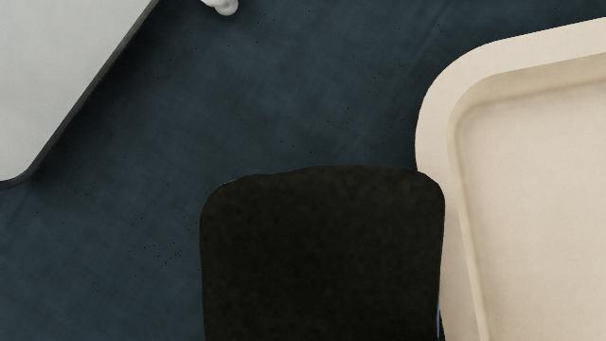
Query: Checking: how far is the spot at <405, 285> from my camera right now?
Result: 14 cm
Query: How far away from the viewer does the spot at <300, 319> sit?
Result: 14 cm
Query: Is the spot at <34, 142> less than 8 cm out from the lens? Answer yes or no.
Result: no
